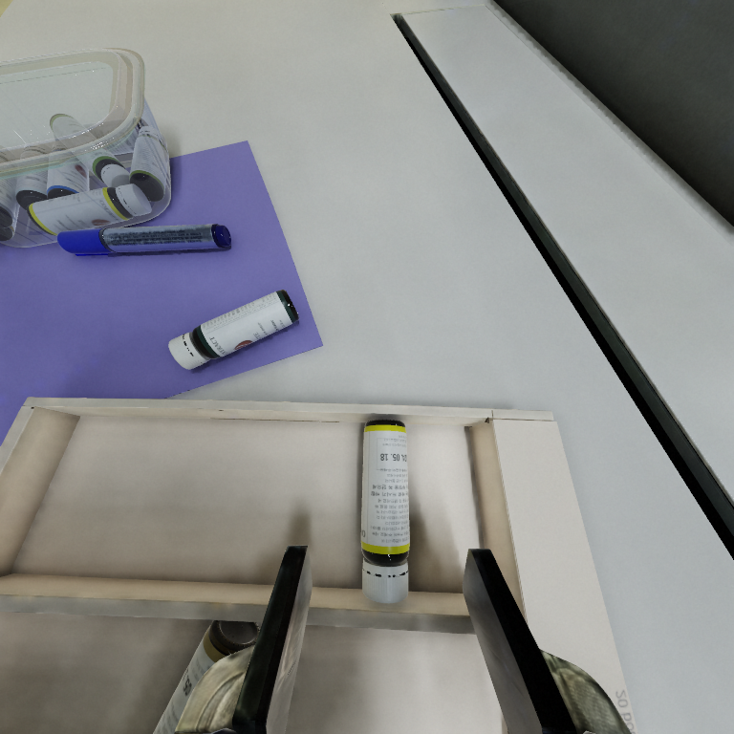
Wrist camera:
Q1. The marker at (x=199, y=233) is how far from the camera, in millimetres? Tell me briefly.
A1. 198 mm or so.

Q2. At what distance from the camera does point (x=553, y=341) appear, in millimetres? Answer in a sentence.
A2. I'd estimate 182 mm.

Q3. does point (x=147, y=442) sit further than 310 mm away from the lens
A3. No

